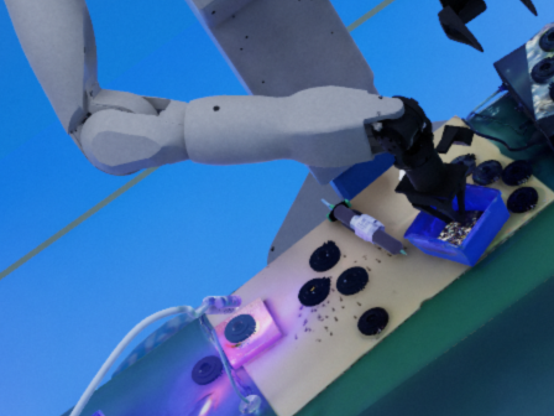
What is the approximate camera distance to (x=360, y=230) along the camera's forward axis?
3.01 m

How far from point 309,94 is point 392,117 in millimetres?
135

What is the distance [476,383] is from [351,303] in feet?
0.98

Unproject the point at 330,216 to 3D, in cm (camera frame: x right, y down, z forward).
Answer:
(8.7, 1.3, 307.2)

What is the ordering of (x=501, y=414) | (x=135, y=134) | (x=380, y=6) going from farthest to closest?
(x=380, y=6) > (x=135, y=134) > (x=501, y=414)

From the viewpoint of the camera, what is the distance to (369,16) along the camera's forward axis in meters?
4.66

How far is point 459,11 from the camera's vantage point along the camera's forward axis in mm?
2739

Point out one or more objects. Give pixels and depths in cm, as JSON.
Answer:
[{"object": "cardboard sheet", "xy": [319, 333], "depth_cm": 293.0}, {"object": "lamp", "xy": [225, 303], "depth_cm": 287.2}]

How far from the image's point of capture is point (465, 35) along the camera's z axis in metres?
2.67

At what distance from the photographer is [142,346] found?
3187 mm

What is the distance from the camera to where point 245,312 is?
302.1cm

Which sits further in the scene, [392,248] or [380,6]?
[380,6]

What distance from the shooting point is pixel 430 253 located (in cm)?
292.3

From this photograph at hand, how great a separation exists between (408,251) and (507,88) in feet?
1.09

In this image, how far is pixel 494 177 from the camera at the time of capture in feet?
9.74

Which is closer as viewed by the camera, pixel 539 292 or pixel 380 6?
pixel 539 292

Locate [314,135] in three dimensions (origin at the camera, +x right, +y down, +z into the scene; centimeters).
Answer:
(5.5, -10.6, 276.7)

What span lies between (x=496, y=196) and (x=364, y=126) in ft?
0.83
